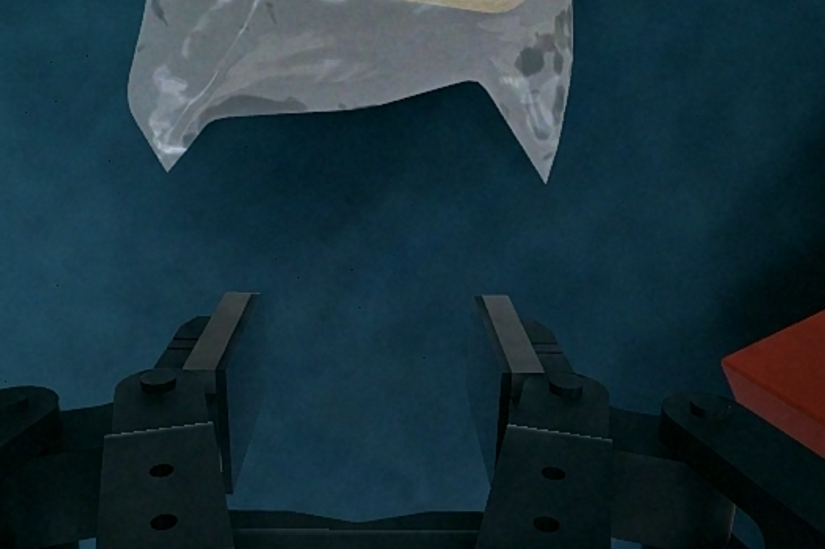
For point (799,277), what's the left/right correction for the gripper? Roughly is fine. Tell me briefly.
Around 12 centimetres to the right.

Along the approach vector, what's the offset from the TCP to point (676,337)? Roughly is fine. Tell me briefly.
Approximately 6 centimetres.

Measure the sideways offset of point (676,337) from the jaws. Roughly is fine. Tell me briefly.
It's 8 centimetres to the right.

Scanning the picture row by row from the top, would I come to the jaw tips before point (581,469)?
Yes.

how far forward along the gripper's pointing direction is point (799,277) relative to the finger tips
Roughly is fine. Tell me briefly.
Approximately 6 centimetres.

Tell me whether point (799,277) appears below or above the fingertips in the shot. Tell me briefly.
Point (799,277) appears above the fingertips in the shot.

